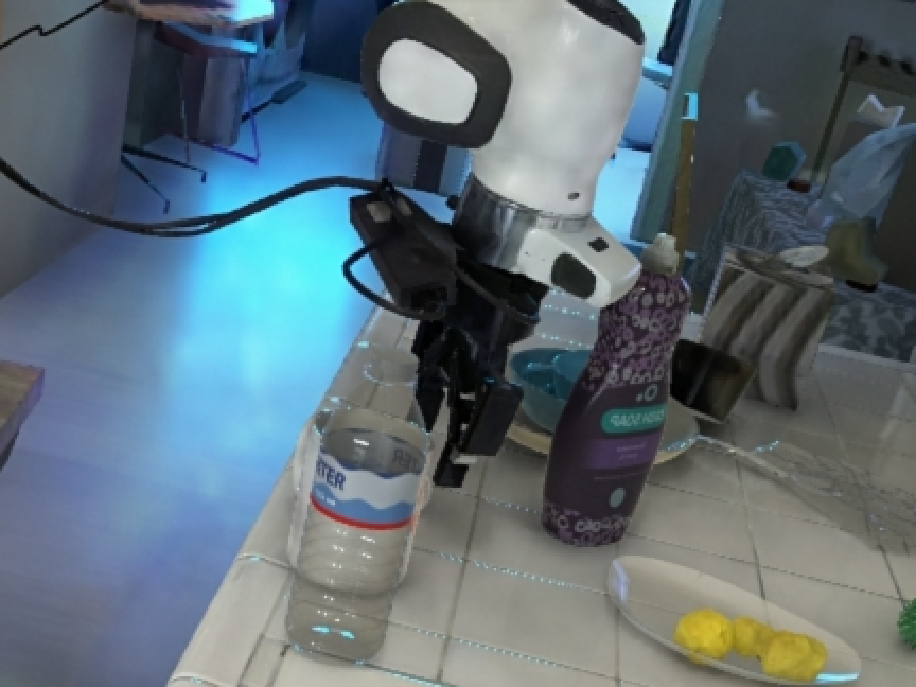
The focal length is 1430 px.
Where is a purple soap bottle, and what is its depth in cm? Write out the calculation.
Location: (605, 431)
Edge pixels: (571, 544), (662, 273)
Apparent size = sqrt((662 - 571)^2 + (544 - 273)^2) = 286 px
Actual size ≈ 21.5 cm
Depth = focal length * actual size / apparent size = 1430 * 21.5 / 286 = 107.5 cm
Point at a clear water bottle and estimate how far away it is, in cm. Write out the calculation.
Location: (342, 575)
Edge pixels: (328, 665), (388, 379)
Apparent size = sqrt((388 - 328)^2 + (665 - 379)^2) = 292 px
Actual size ≈ 17.9 cm
Depth = focal length * actual size / apparent size = 1430 * 17.9 / 292 = 87.7 cm
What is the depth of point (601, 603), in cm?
100.7
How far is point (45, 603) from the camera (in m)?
2.56
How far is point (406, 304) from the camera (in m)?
0.90
